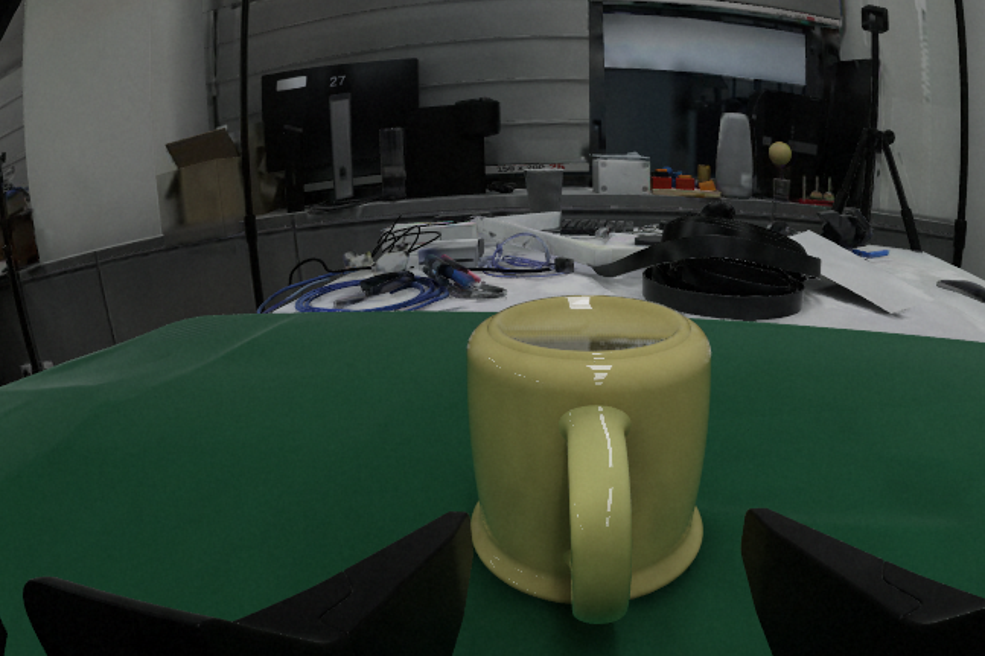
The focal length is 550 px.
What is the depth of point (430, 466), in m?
0.265
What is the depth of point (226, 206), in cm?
136.3
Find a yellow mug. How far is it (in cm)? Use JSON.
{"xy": [585, 534], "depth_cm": 13.5}
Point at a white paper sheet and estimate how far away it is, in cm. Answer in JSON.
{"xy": [870, 285], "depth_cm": 69.7}
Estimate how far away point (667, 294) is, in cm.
60.2
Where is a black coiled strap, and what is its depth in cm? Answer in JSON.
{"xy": [722, 277], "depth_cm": 58.2}
